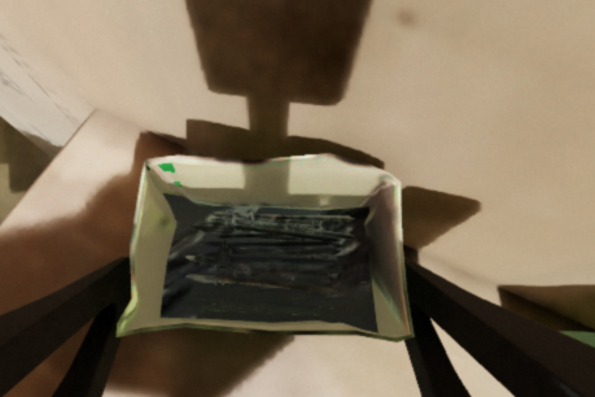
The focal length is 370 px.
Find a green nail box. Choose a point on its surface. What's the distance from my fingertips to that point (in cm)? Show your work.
Where the fingertips would meet: at (263, 271), depth: about 12.6 cm
Green nail box: at (152, 236), depth: about 11.5 cm
Ahead = object depth - fingertip depth = 11.5 - 12.6 = -1.1 cm
Right of the fingertips: about -3.5 cm
Down from the fingertips: about -1.5 cm
Distance = sqrt(ahead^2 + right^2 + down^2) = sqrt((-1.1)^2 + (-3.5)^2 + (-1.5)^2) = 4.0 cm
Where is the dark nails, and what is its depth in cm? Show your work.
Location: (183, 252)
Opposite edges: (167, 261), (369, 261)
Apparent size = 369 - 167 = 202 px
Actual size: about 7.2 cm
Distance = focal length * actual size / apparent size = 370 * 7.2 / 202 = 13.2 cm
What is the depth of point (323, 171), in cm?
11.7
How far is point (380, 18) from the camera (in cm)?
7.6
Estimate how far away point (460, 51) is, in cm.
7.4
